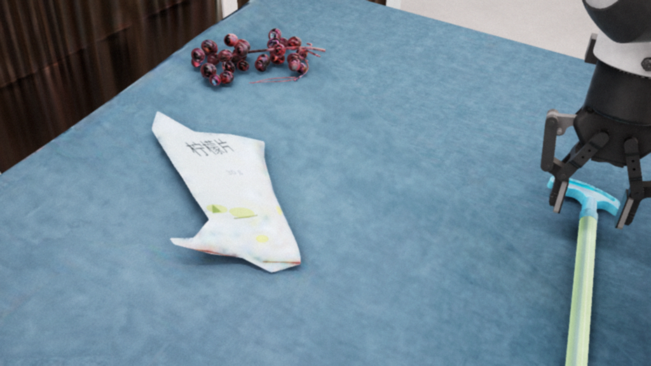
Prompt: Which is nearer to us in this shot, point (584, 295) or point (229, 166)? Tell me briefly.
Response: point (584, 295)

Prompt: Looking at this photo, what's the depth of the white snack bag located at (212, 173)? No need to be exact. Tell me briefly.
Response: 76 cm, roughly.

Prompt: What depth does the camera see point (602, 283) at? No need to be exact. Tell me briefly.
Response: That's 70 cm.

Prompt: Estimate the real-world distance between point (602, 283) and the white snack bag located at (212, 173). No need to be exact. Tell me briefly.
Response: It comes to 42 cm.

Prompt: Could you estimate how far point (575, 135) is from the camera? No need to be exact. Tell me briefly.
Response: Close to 90 cm.

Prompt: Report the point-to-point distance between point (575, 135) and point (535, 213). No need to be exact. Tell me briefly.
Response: About 17 cm, straight-line.

